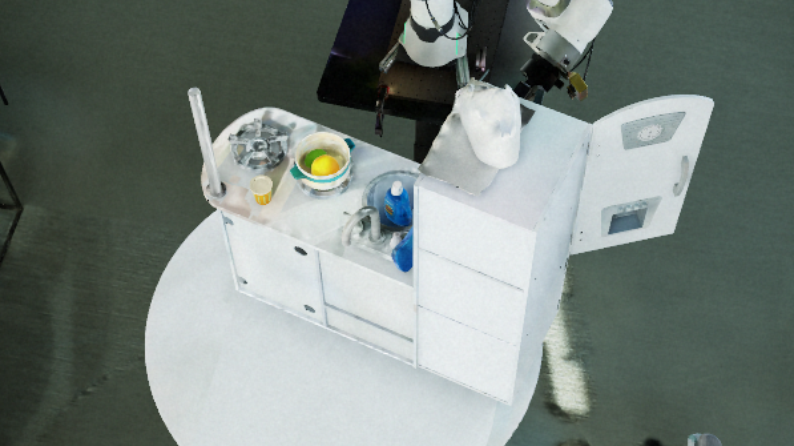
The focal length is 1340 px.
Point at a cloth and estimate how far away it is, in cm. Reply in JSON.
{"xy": [492, 131], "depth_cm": 255.8}
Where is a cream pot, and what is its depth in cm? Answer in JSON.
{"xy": [345, 145], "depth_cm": 298.9}
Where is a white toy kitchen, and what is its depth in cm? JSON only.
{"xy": [507, 278], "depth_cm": 271.5}
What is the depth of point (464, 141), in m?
2.60
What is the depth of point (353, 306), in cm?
314.5
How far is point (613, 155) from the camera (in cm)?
273.1
